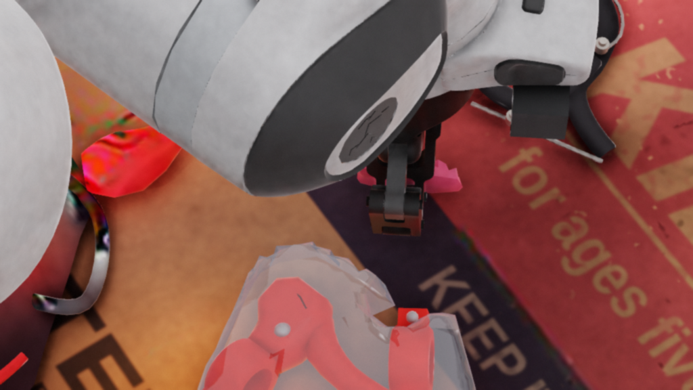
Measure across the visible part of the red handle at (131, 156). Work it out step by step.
Real size: about 3.5 cm
Endpoints: (125, 130), (139, 191)
Size in the image = sqrt((139 - 125)^2 + (191 - 130)^2) = 63 px
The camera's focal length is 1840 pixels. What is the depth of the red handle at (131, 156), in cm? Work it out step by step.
Distance from the camera = focal length * real size / size in the image = 1840 * 3.5 / 63 = 102.2 cm
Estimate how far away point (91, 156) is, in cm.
99.3
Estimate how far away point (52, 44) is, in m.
0.72
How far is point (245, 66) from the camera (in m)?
0.68
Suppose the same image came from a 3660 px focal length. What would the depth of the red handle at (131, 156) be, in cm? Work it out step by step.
Distance from the camera = focal length * real size / size in the image = 3660 * 3.5 / 63 = 203.3 cm
